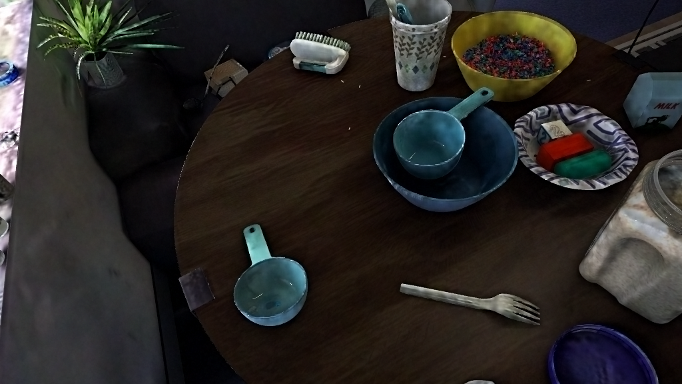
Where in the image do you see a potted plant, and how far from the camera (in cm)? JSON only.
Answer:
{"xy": [102, 70], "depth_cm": 160.3}

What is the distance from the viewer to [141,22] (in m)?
1.431

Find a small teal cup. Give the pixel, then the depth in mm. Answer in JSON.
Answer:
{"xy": [264, 299], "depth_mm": 493}

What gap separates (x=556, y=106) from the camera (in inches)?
23.53

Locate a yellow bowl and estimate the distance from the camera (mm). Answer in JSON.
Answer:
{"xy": [504, 23], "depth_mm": 701}

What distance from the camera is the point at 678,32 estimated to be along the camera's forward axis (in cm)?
106.1

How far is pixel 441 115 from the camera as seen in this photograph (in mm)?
569

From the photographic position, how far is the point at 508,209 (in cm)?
54.5

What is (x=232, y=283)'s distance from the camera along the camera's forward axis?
0.514m

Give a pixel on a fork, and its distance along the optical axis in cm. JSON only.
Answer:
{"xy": [505, 306], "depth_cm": 45.4}

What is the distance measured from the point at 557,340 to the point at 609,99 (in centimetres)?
41.0

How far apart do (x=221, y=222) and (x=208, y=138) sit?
0.168m

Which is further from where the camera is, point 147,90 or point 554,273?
point 147,90

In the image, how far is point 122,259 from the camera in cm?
136.4

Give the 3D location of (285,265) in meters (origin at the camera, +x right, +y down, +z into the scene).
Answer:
(-0.065, 0.085, 0.498)

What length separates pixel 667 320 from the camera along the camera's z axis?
0.430m

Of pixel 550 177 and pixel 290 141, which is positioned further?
pixel 290 141

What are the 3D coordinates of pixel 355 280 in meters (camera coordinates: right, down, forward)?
(0.018, 0.103, 0.503)

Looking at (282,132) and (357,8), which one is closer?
(282,132)

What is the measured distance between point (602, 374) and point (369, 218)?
29.4 cm

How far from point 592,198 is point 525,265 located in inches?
5.49
